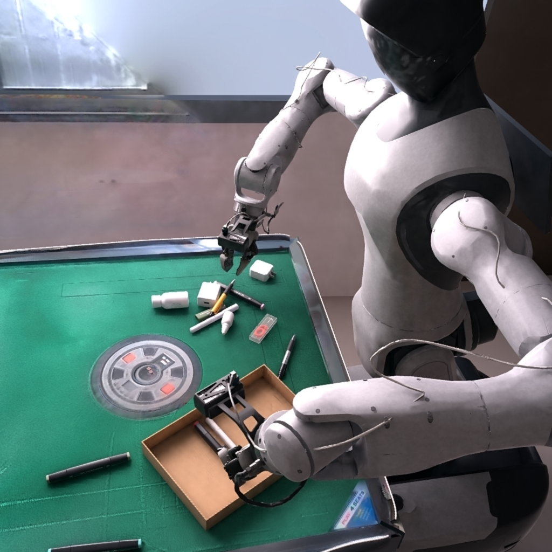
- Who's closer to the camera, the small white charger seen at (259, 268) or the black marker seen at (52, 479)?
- The black marker
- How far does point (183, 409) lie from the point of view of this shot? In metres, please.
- ~1.23 m
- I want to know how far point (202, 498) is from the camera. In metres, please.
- ~1.08 m
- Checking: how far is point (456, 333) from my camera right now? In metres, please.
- ~1.32 m
